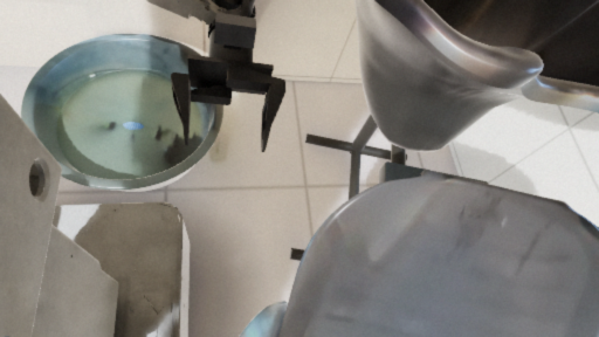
Prompt: Distance between the spot at pixel (567, 310) and the spot at pixel (73, 57) please
(Unit: mm) Answer in JSON.
Response: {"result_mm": 1211}

Prompt: Which is closer to the camera if you compare the spot at pixel (27, 142) and the spot at pixel (82, 82)? Answer in JSON.
Response: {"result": "spot at pixel (27, 142)"}

Prompt: Next, the distance between the spot at pixel (71, 298) and the spot at pixel (205, 112). (Unit: mm) Answer in JSON.
Response: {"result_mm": 721}

